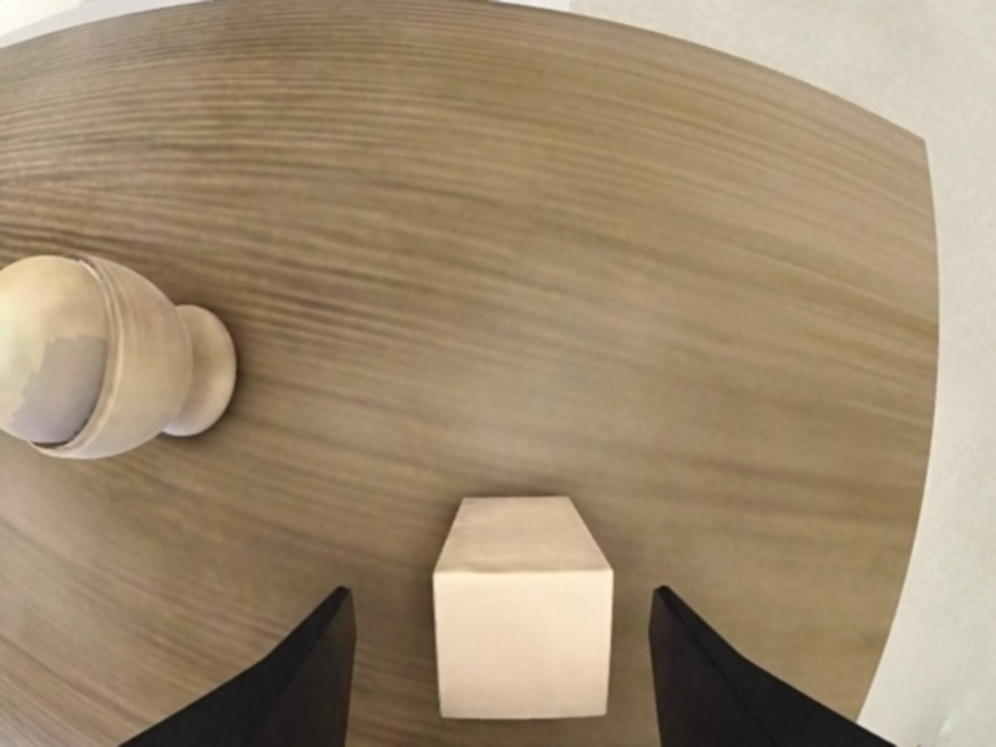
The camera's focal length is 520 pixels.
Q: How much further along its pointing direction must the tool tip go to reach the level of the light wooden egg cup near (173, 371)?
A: 1.4 centimetres
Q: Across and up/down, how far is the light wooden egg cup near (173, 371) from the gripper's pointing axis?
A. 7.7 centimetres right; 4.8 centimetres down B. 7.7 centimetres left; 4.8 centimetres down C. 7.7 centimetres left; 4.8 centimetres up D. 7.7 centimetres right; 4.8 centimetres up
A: C
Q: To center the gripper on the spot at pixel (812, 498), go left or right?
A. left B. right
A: B
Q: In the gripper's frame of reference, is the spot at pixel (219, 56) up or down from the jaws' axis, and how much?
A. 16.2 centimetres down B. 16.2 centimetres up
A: B
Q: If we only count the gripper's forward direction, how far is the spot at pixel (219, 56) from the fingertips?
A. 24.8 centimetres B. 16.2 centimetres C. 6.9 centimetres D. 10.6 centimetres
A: C
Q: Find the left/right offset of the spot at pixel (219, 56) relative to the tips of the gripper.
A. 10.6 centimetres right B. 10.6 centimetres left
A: B
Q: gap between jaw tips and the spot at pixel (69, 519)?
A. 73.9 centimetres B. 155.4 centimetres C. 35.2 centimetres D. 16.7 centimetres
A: D
